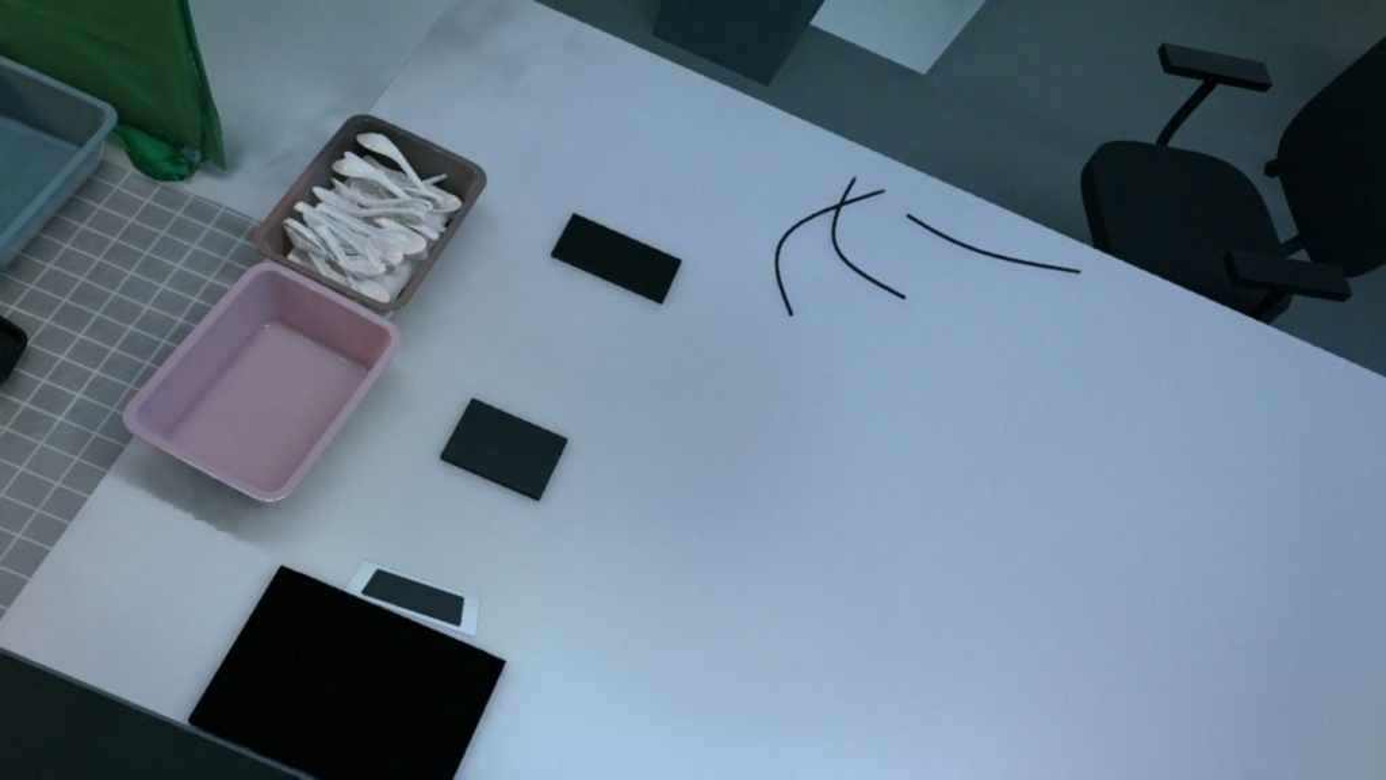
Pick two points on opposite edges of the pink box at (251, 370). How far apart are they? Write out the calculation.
Physical size ≈ 23.4 cm
Edge pixels: (195, 328), (336, 434)
Apparent size = √((336 − 195)² + (434 − 328)²) = 176 px
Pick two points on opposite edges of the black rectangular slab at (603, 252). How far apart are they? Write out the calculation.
Physical size ≈ 18.9 cm
Edge pixels: (561, 234), (672, 282)
Apparent size = √((672 − 561)² + (282 − 234)²) = 121 px
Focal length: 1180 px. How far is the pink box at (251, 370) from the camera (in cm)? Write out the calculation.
Depth = focal length × physical size ÷ apparent size = 1180 × 23.4 ÷ 176 = 156.9 cm
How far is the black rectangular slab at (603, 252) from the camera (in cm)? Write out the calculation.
Depth = focal length × physical size ÷ apparent size = 1180 × 18.9 ÷ 121 = 184.3 cm
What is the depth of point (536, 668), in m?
1.493
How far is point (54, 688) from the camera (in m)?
2.032
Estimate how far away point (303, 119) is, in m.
1.847
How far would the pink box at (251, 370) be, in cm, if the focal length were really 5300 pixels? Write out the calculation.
Depth = focal length × physical size ÷ apparent size = 5300 × 23.4 ÷ 176 = 704.7 cm
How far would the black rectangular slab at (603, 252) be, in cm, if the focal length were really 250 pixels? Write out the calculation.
Depth = focal length × physical size ÷ apparent size = 250 × 18.9 ÷ 121 = 39.0 cm
